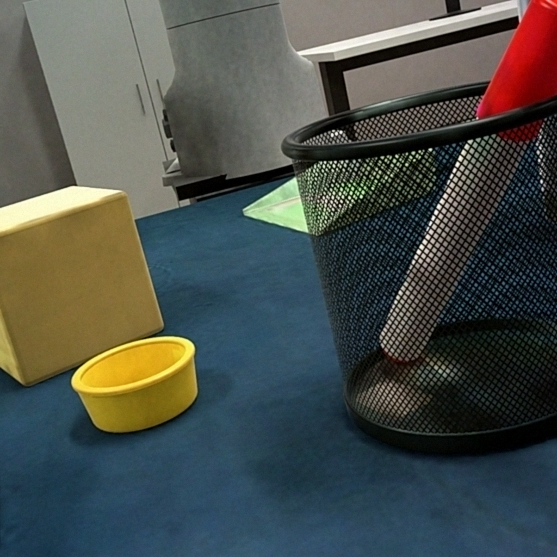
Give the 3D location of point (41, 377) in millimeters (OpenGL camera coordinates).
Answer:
(-107, -45, -366)

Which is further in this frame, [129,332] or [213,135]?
[213,135]

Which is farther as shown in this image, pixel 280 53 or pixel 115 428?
pixel 280 53

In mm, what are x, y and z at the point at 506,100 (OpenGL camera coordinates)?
(59, 46, -212)

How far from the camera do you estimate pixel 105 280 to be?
37.6 centimetres

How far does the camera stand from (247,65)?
0.724m

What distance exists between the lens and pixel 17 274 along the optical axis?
354mm

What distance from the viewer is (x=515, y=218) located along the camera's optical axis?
0.694ft

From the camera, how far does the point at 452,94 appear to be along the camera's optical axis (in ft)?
0.914

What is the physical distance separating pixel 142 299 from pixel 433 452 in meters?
0.192

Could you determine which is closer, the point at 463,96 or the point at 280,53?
the point at 463,96

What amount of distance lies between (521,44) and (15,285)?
23.9cm

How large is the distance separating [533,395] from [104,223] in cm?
20.9

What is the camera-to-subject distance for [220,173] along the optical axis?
0.744 metres

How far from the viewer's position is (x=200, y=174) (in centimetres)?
75.8

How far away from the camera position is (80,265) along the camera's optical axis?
1.211ft
